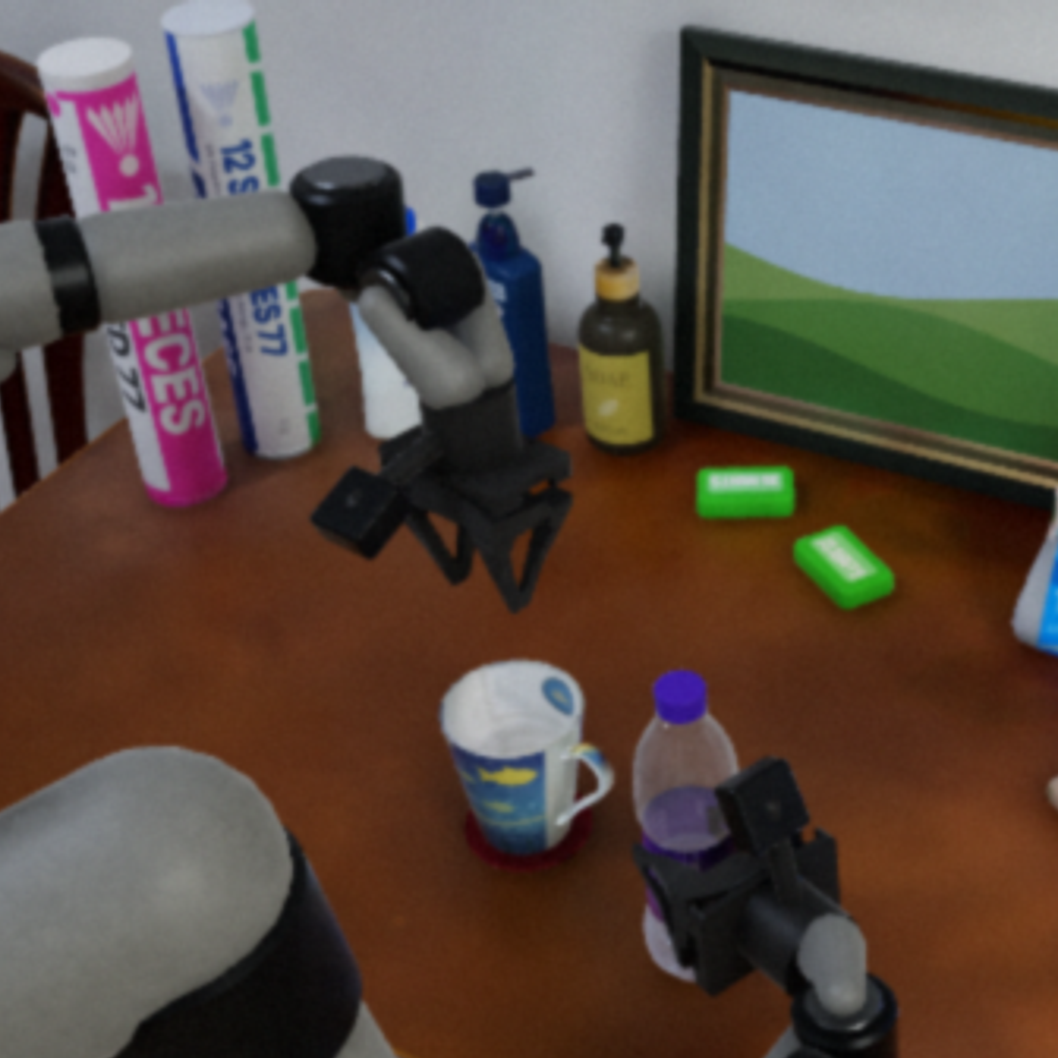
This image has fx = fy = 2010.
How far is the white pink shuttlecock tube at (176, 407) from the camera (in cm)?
159.8
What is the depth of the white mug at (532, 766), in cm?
134.0
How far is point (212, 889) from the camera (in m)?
0.594
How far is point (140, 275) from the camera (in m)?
1.090
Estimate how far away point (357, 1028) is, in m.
0.671
